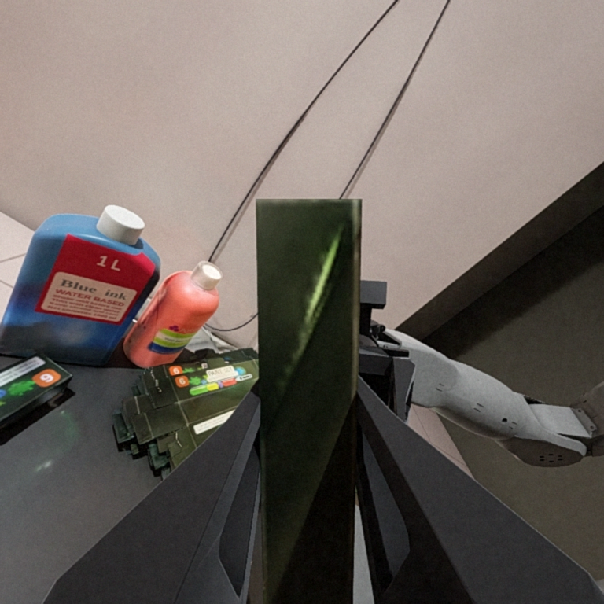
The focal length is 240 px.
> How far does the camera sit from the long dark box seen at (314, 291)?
8.1 centimeters or so.
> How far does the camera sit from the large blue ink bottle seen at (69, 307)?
25.4 centimeters or so.
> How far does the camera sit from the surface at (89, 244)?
22.2 centimeters or so.
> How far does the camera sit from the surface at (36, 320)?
25.1 centimeters or so.
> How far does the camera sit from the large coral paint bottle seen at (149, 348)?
33.7 centimeters or so.
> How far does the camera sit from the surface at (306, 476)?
8.7 centimeters or so.
